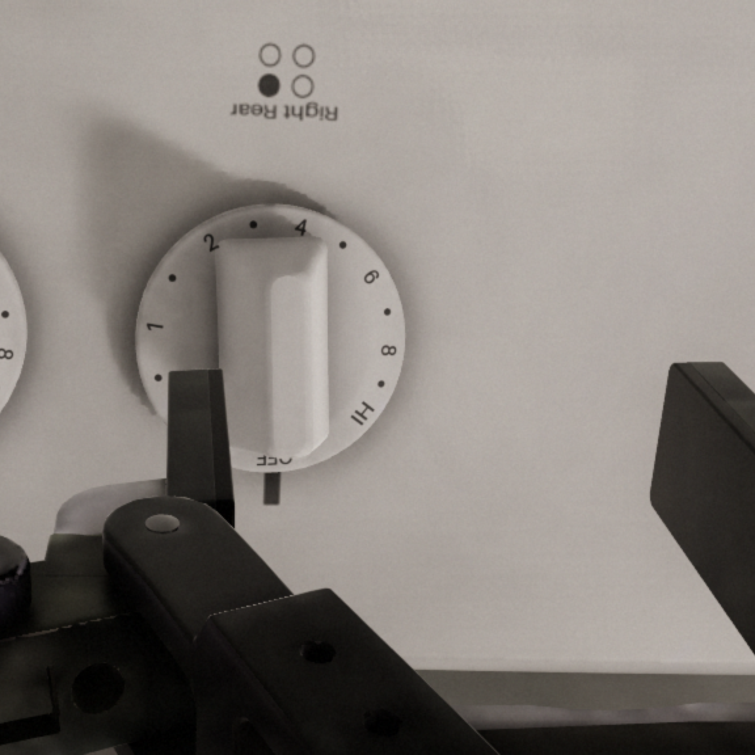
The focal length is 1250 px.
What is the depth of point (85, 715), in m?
0.118
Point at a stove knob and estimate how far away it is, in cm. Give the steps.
Location: (334, 311)
Opposite edges: (158, 263), (384, 407)
Apparent size = √((384 − 158)² + (407 − 263)²) = 268 px
Actual size ≈ 5.2 cm
Depth = focal length × actual size / apparent size = 1250 × 5.2 / 268 = 24.3 cm
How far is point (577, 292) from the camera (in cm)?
25.0
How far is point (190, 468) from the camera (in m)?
0.134
